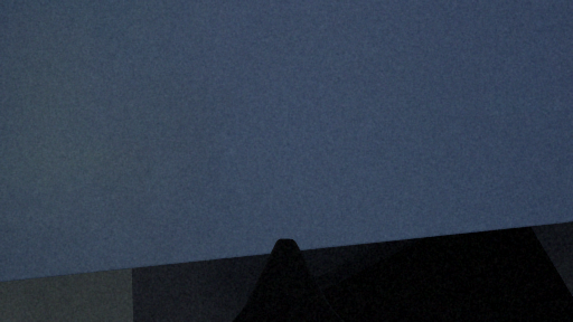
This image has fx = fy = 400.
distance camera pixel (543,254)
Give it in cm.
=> 72.9 centimetres.
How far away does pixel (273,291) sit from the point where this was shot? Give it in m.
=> 0.076 metres.
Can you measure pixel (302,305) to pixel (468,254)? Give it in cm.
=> 74.9 centimetres.
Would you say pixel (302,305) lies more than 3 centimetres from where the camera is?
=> Yes.
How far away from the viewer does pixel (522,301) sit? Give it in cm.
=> 71.4 centimetres.
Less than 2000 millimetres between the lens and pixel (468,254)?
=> Yes.
